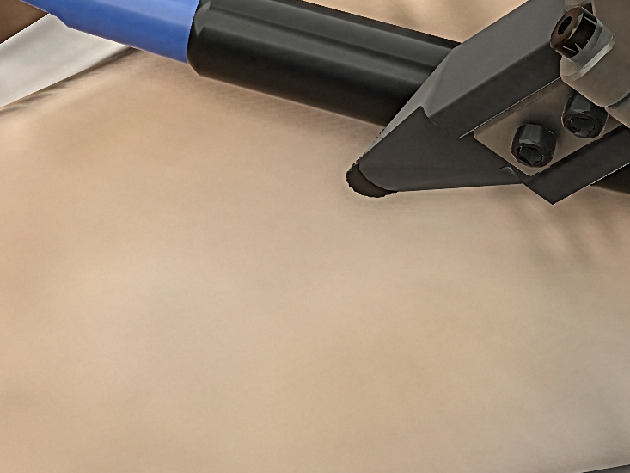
In terms of distance to the camera, between pixel [67, 136] and pixel [0, 99] the larger belongs to pixel [0, 99].
The range from the camera to the black marker pen at [377, 75] is 0.409 metres.
The z-distance from the camera to pixel [408, 76] is 0.408 metres.
The distance between the lens and pixel [581, 54] is 0.330 metres.
